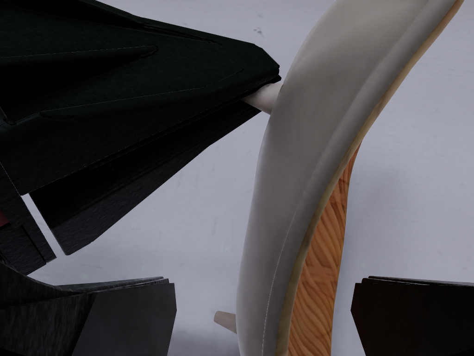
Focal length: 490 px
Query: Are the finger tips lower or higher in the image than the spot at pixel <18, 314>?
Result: Higher
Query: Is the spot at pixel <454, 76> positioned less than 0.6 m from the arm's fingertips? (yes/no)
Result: Yes
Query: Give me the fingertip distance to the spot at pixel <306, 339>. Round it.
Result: 0.13 m
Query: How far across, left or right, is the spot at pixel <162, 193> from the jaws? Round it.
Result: 0.06 m left
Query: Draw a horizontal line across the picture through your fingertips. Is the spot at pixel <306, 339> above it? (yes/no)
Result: No
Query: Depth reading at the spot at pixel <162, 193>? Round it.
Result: 0.34 m
